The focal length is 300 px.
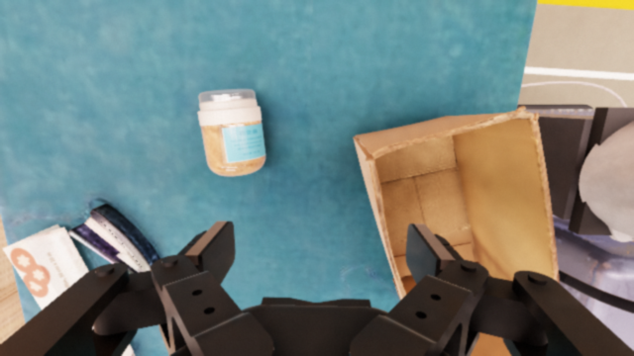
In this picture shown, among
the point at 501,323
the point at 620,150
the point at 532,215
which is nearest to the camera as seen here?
the point at 501,323

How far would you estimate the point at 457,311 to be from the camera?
0.070 m

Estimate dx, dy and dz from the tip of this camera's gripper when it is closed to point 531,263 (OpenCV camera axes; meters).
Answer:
(0.212, 0.056, 0.143)

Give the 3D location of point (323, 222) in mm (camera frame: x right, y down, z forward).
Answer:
(9, 65, 425)

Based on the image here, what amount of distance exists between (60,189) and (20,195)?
0.062m

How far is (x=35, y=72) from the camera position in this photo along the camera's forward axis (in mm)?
383

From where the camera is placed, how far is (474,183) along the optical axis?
1.200ft

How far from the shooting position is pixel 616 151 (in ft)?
1.170

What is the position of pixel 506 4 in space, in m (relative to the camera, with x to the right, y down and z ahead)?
(0.226, -0.208, 0.352)

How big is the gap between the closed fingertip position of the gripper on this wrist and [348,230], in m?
0.283

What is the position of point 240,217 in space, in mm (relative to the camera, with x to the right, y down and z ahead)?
(-111, 56, 425)

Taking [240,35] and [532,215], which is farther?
[240,35]

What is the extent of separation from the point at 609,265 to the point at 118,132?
2.309ft

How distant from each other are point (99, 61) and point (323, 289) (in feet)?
1.431

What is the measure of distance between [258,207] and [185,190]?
10.4 cm

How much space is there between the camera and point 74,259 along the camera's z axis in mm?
422

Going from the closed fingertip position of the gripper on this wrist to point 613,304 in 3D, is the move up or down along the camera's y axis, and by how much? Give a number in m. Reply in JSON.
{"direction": "down", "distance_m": 0.107}

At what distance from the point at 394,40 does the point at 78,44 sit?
397 mm

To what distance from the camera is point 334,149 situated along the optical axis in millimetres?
399

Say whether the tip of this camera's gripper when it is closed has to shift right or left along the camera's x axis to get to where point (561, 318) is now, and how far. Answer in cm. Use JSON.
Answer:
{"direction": "right", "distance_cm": 6.0}

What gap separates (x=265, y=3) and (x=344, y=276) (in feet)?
1.262

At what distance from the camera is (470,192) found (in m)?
0.384

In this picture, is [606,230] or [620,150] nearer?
[620,150]

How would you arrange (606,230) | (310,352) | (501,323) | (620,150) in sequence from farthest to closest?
(606,230), (620,150), (501,323), (310,352)

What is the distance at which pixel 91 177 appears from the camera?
415 millimetres

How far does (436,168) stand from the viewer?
39.4 centimetres
